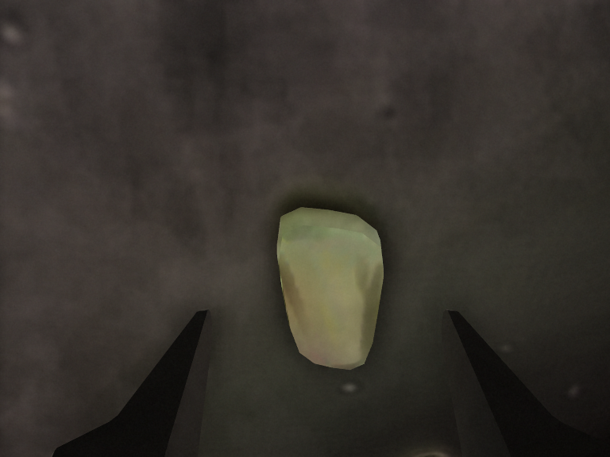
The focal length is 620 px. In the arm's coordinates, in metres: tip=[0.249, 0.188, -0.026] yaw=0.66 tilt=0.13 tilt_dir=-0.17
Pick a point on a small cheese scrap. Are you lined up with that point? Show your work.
Small cheese scrap: pixel (330, 330)
Going straight down, the gripper lands at: (323, 292)
Gap right in the image ≈ 0.001 m
Gap up in the image ≈ -0.010 m
Image right, in the arm's axes = (cos(yaw), sin(yaw)) = (cos(0.66), sin(0.66)) = (0.790, 0.613)
Image up, in the arm's axes = (-sin(yaw), cos(yaw)) = (-0.613, 0.790)
Move = gap right * image right + gap up * image up = 0.001 * (0.790, 0.613) + (-0.010) * (-0.613, 0.790) = (0.007, -0.007) m
Target = tip + move = (0.249, 0.188) + (0.007, -0.007) = (0.256, 0.181) m
Distance to move = sqrt(0.007^2 + (-0.007)^2) = 0.010 m
Lined up (within 0.02 m)? 0.010 < 0.02, so yes
